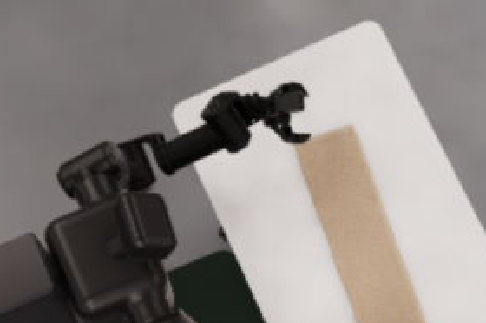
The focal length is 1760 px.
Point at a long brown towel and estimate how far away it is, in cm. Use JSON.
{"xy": [372, 257], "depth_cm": 447.2}
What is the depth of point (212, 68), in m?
5.53
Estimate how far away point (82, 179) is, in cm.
397.4
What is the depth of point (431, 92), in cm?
548.2
